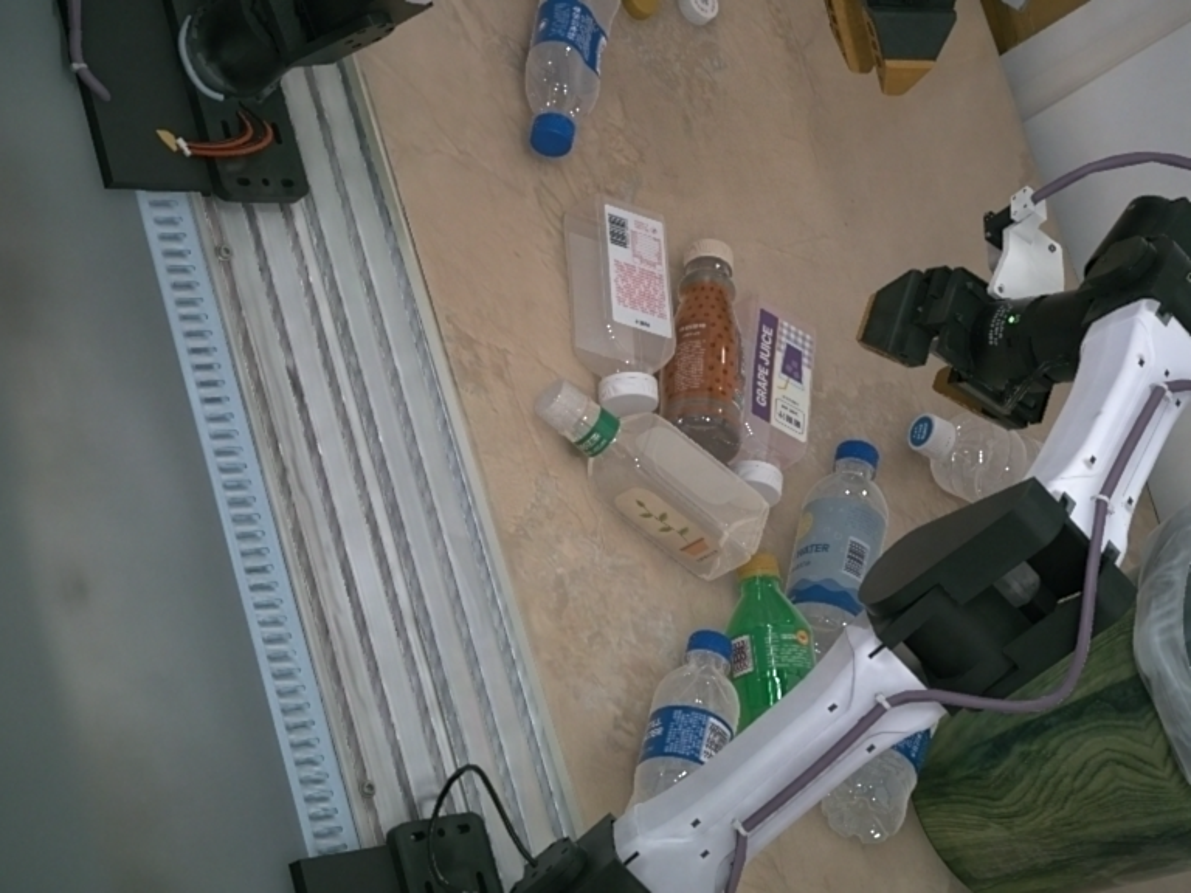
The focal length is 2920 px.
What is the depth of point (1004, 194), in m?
2.40
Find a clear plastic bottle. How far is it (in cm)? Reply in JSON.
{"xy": [616, 234], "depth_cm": 201.7}
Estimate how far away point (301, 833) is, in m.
1.71
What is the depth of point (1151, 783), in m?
1.90
